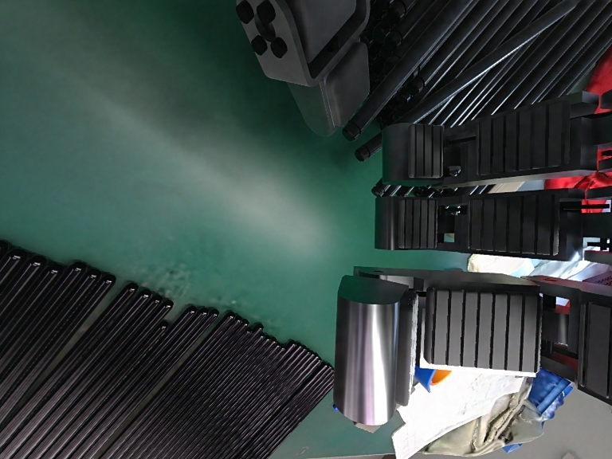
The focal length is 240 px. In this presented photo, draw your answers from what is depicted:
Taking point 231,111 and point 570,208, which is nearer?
point 570,208

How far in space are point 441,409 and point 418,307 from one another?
575 millimetres

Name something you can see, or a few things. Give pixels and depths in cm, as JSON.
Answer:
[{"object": "black rod", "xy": [400, 76], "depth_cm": 10.6}]

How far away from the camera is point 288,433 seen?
0.987 feet

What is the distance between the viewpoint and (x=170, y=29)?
0.383ft

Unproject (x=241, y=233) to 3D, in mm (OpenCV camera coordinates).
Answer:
(-48, 3, 175)

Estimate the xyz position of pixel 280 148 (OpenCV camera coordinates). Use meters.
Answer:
(-0.018, -0.055, 0.162)

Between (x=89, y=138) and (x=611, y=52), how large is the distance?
0.501m

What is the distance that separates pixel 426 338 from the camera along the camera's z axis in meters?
0.064

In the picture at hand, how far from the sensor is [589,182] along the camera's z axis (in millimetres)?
319

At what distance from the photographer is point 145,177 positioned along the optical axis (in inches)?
5.37

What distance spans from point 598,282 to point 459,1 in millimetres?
916

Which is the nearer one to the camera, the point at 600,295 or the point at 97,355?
the point at 600,295

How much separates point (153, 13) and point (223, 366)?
244mm

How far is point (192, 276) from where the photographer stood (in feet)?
0.564

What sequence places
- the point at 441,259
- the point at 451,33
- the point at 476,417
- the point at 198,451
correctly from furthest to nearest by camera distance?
the point at 476,417, the point at 441,259, the point at 198,451, the point at 451,33

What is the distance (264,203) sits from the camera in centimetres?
17.3

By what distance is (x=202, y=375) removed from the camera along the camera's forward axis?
0.663 ft
